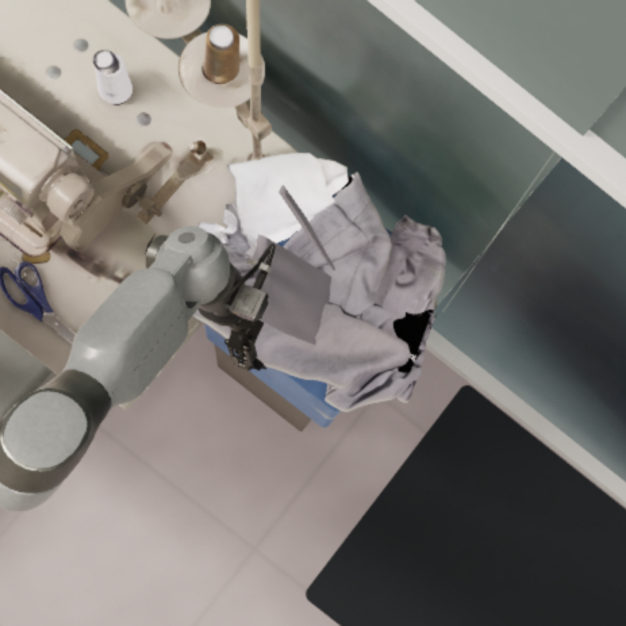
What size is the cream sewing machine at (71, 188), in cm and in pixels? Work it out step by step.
Real span: about 6.7 cm
Endpoints: (50, 210), (83, 177)
Span in the image = sqrt((83 - 50)^2 + (210 - 177)^2) = 47 px
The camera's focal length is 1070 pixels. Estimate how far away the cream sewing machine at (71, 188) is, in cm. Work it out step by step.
Depth = focal length * real span / span in the image = 1070 * 6.7 / 47 = 152.5 cm
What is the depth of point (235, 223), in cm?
172.1
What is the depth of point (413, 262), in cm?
181.4
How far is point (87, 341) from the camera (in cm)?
124.9
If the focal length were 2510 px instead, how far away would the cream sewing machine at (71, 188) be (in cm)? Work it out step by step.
Depth = focal length * real span / span in the image = 2510 * 6.7 / 47 = 357.8 cm
